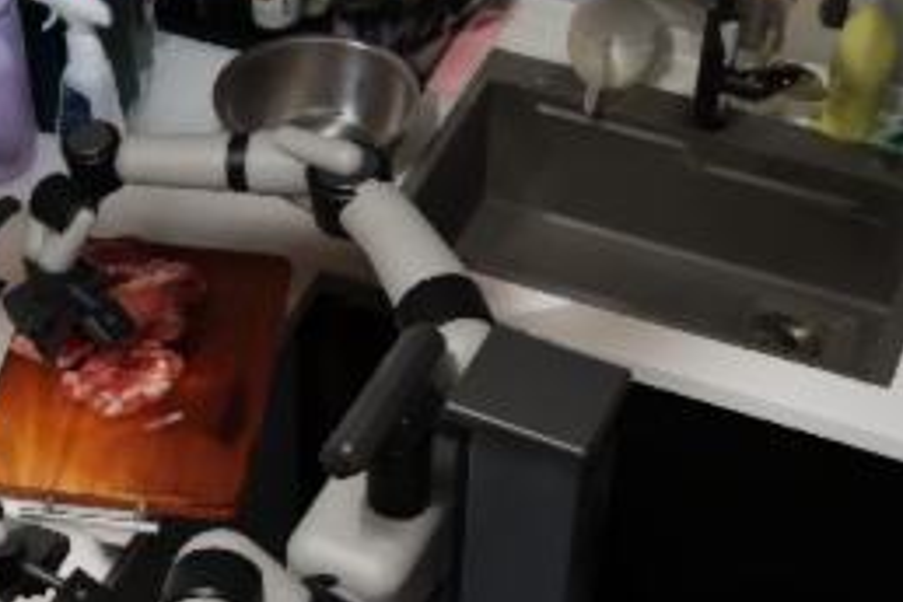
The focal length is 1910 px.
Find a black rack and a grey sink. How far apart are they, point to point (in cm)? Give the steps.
Black rack: pixel (442, 15), depth ≈ 263.1 cm
Grey sink: pixel (495, 204), depth ≈ 273.2 cm
Difference in the image plane ≈ 26.3 cm
Depth difference = 273.2 - 263.1 = 10.1 cm
Straight-line distance = sqrt(difference in the image plane^2 + depth difference^2) = sqrt(26.3^2 + 10.1^2) = 28.2 cm
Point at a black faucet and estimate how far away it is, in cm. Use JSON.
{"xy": [726, 50], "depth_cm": 244.4}
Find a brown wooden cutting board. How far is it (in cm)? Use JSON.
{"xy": [54, 463], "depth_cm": 203.9}
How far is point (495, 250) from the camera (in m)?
2.663
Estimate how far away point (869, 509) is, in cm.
226.3
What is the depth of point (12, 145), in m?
2.358
